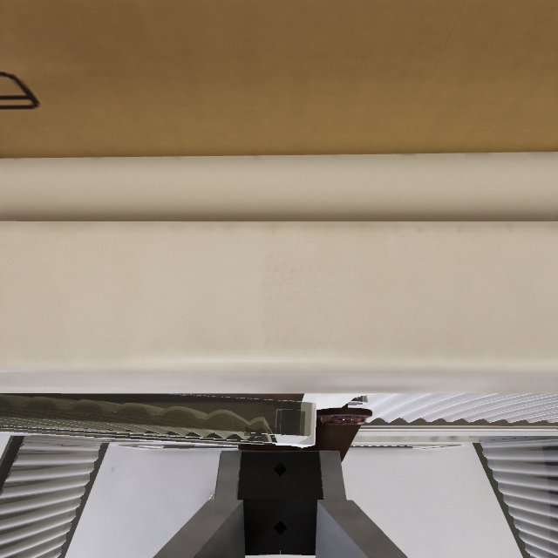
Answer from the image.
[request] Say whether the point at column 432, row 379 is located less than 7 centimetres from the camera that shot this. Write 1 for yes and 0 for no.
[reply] 0
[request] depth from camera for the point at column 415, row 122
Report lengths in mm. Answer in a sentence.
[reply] Seen from the camera, the point at column 415, row 122 lies at a depth of 105 millimetres.
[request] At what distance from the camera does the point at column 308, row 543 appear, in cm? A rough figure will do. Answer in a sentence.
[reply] The range from the camera to the point at column 308, row 543 is 13 centimetres.
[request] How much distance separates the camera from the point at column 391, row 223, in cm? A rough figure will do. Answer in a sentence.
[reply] The point at column 391, row 223 is at a depth of 10 centimetres.
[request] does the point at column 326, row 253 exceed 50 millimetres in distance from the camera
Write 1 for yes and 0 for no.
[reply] 1
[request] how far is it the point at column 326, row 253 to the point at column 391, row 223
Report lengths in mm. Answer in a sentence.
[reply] The point at column 326, row 253 and the point at column 391, row 223 are 13 millimetres apart.
